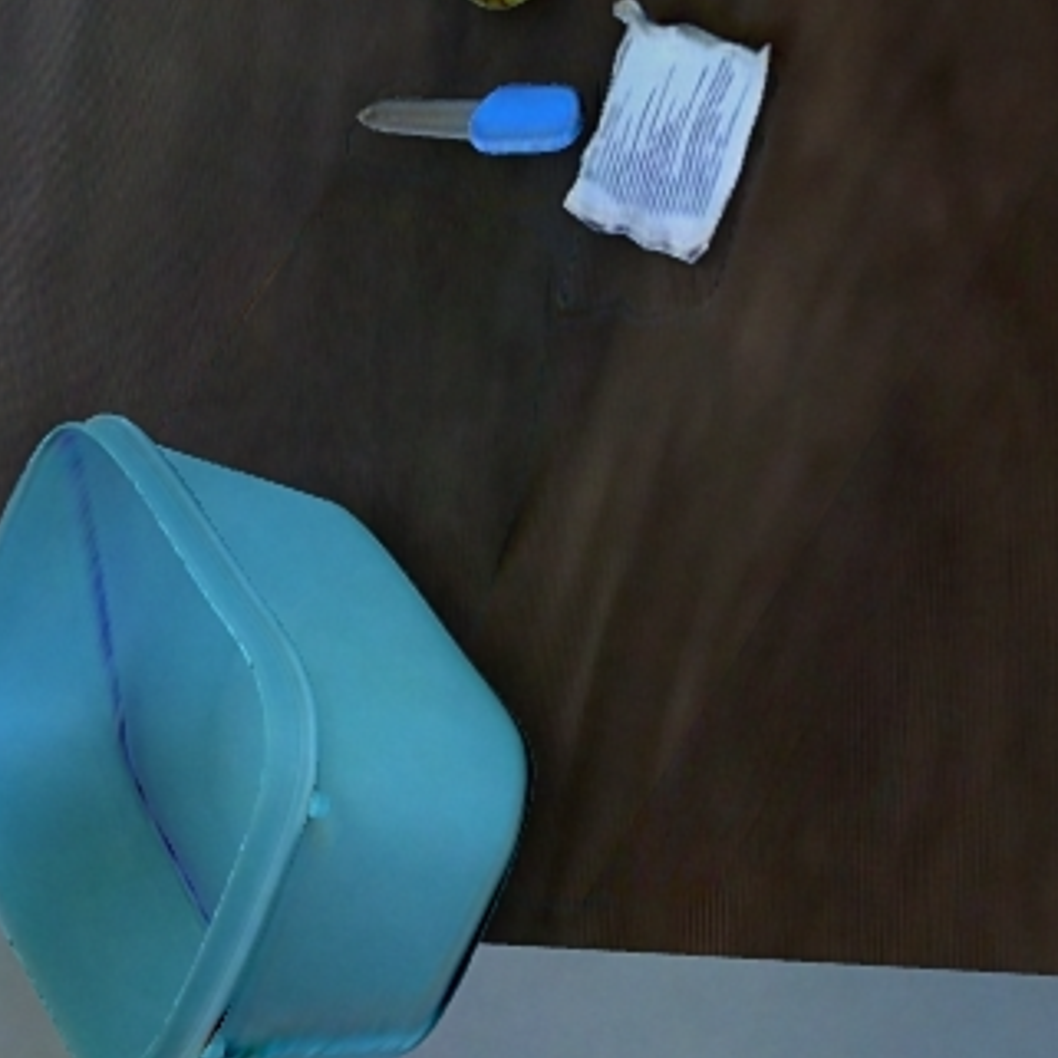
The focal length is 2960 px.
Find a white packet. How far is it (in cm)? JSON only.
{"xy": [683, 149], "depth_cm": 56.2}
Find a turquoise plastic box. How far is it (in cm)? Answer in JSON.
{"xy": [186, 858], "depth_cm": 62.4}
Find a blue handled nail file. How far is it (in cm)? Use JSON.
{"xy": [532, 123], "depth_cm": 61.0}
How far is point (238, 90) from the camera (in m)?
0.723
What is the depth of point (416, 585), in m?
0.613
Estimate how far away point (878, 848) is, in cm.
48.8
